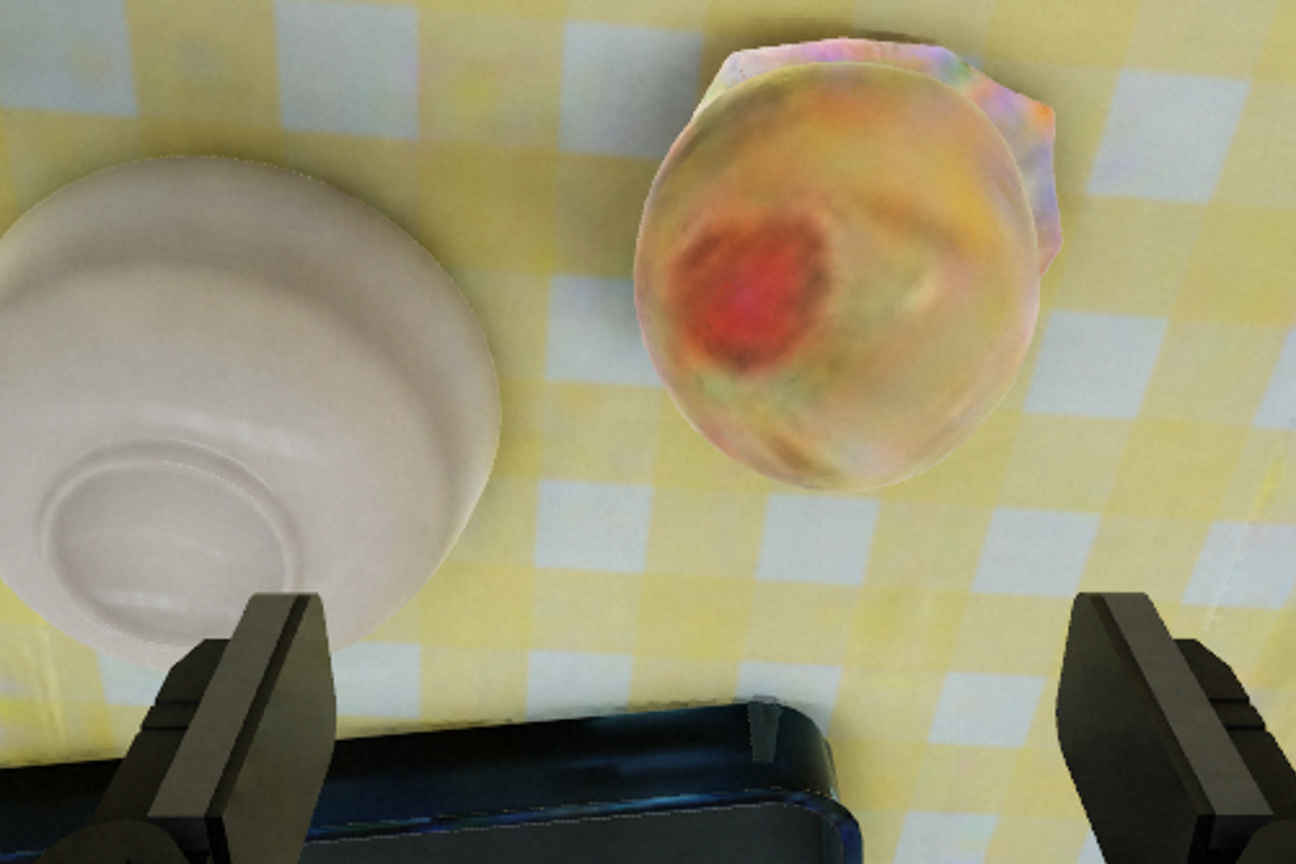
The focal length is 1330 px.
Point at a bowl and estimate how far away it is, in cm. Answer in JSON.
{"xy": [174, 425], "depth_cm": 24.2}
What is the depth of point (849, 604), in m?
0.339
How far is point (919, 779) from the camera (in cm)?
37.5
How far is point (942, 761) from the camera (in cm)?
37.1
